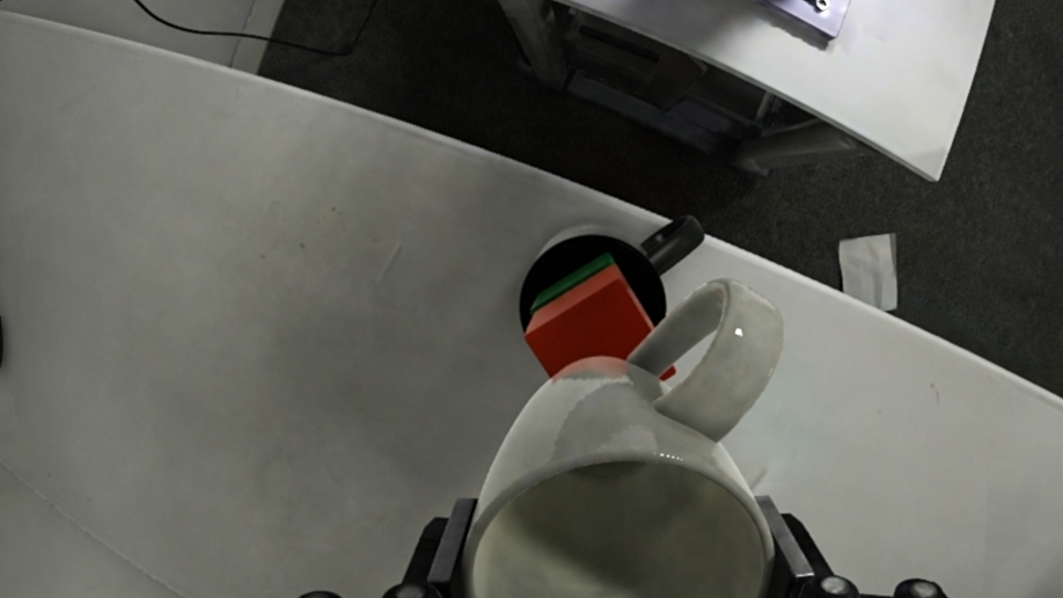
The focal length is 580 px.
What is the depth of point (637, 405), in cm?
13.4
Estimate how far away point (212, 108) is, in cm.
40.0
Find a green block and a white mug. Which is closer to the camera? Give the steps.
Green block: pixel (598, 264), depth ~ 30.7 cm
White mug: pixel (613, 564), depth ~ 17.0 cm
Comparison: 17.0 < 30.7
Closer to the camera: white mug
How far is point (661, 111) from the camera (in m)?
1.110
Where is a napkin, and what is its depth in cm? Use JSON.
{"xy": [860, 269], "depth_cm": 131.3}
